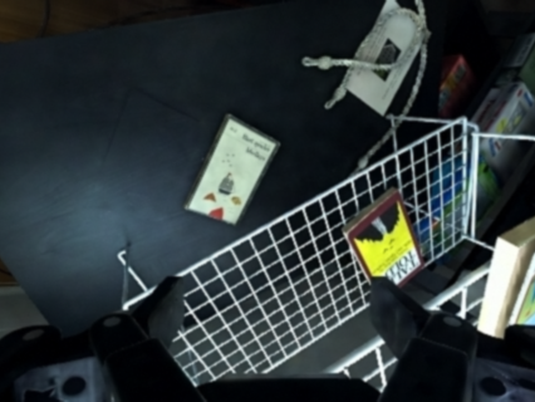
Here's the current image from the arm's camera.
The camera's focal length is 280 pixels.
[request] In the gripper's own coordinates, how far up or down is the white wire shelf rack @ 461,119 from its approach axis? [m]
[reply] 0.135 up
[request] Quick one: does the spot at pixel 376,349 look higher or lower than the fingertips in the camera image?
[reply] lower
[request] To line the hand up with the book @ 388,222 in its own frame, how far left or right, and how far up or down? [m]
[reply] 0.180 right / 0.020 down
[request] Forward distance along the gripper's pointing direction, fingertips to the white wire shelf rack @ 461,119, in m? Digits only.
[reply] 0.302
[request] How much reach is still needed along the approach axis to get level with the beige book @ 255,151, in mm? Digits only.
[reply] 369
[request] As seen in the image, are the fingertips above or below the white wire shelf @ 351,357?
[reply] above
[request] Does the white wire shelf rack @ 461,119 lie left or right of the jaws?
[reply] right
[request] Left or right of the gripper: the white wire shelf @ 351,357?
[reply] right
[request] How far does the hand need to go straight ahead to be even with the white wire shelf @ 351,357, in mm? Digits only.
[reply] 42
